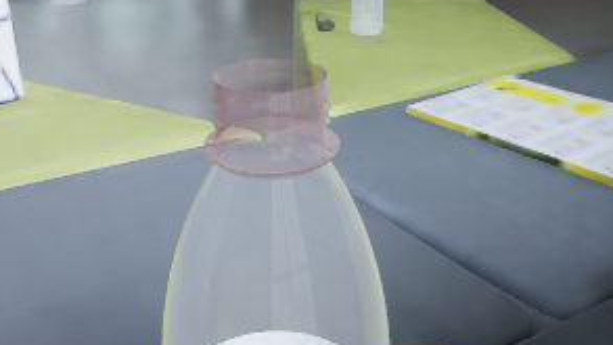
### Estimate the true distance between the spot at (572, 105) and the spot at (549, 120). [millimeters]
Around 77 millimeters, point to point.

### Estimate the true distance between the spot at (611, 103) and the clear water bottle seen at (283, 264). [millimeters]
Around 897 millimeters, point to point.

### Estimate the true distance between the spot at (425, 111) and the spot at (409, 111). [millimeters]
Around 27 millimeters, point to point.

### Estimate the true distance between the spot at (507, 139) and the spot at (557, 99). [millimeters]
Around 187 millimeters, point to point.

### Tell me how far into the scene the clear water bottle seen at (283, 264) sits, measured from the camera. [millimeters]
Its depth is about 146 millimeters.

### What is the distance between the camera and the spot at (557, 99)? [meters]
Somewhere near 0.947 meters.

